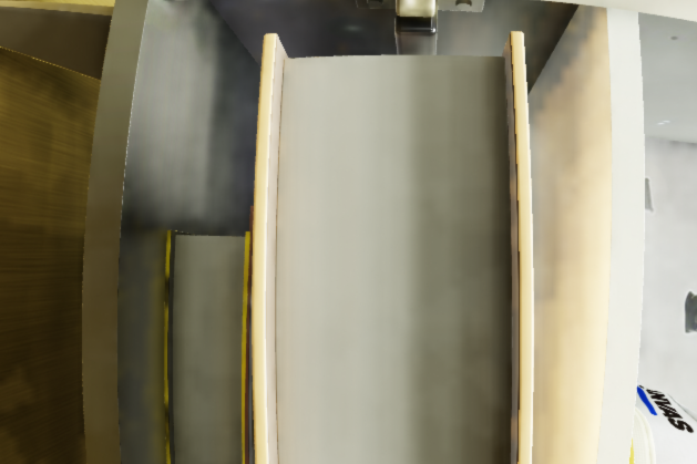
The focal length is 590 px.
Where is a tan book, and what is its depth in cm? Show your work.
Pixel: (359, 460)
Endpoints: (253, 422), (532, 419)
Apparent size = sqrt((532 - 253)**2 + (422 - 419)**2) = 279 px
Physical size ~ 3.8 cm
Distance from the camera = focal length * physical size / apparent size = 590 * 3.8 / 279 = 8.0 cm
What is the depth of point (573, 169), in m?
0.276
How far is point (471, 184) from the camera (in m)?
0.083
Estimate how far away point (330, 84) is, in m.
0.084
